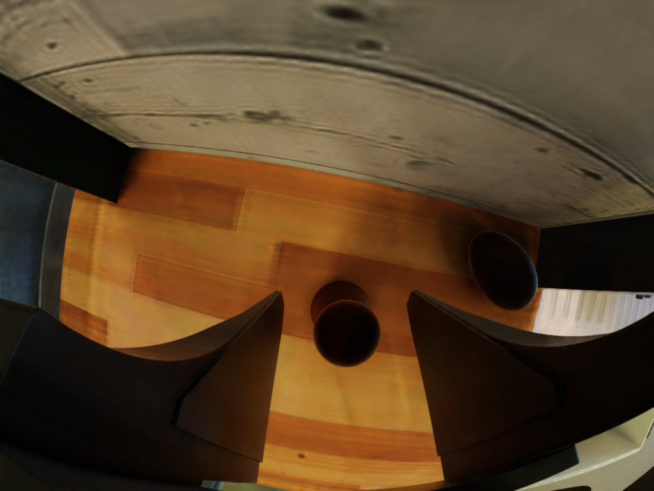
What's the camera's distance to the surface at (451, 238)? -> 19.1 centimeters
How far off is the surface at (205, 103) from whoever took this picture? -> 11.0 centimeters
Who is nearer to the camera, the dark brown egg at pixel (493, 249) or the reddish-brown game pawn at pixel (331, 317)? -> the reddish-brown game pawn
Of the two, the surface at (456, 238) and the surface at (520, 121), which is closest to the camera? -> the surface at (520, 121)
